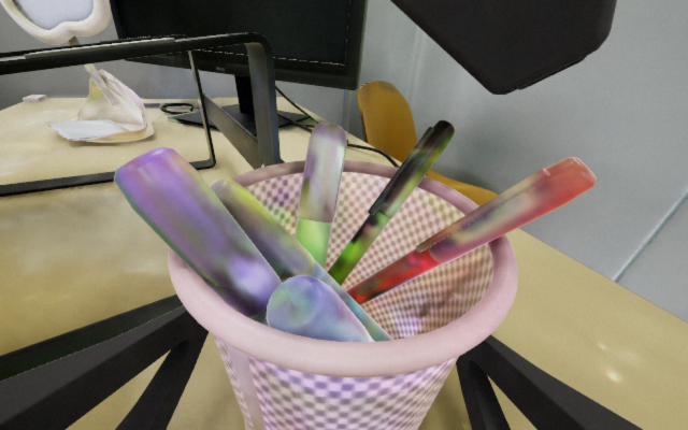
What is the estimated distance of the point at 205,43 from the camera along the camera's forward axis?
0.099m

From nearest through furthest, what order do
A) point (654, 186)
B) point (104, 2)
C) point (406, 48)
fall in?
1. point (104, 2)
2. point (654, 186)
3. point (406, 48)

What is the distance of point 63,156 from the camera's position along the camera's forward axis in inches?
13.72

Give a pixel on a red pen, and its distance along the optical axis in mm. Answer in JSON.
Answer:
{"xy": [409, 268], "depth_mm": 87}

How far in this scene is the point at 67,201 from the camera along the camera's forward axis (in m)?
0.257

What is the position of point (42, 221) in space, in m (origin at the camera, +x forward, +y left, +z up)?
(0.227, 0.254, -0.006)

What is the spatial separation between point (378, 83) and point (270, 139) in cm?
83.4

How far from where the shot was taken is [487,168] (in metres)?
1.093

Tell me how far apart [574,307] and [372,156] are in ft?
1.017

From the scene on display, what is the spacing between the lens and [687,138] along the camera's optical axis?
613mm

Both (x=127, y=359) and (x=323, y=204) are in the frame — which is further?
(x=323, y=204)

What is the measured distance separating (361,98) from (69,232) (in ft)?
2.226

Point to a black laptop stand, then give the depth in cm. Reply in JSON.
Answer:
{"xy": [249, 144], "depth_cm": 18.5}

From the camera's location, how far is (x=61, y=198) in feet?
0.858

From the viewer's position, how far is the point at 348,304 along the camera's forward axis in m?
0.096

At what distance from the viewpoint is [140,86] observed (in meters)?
0.702

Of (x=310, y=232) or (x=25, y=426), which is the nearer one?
(x=25, y=426)

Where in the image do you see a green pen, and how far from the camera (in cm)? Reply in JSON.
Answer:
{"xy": [346, 264], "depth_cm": 10.7}

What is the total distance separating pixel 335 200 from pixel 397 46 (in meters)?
1.267

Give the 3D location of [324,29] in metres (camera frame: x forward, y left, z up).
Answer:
(0.393, 0.029, 0.270)
